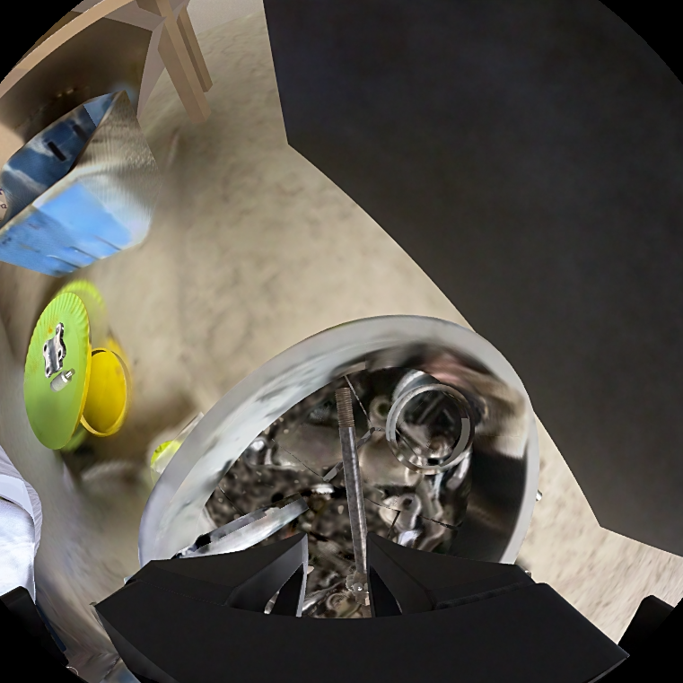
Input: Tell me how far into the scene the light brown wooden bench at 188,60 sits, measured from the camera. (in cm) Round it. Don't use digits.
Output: twenty centimetres
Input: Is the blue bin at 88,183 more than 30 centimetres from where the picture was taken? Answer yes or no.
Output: no
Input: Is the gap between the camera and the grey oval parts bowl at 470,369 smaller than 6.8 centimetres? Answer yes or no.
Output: no
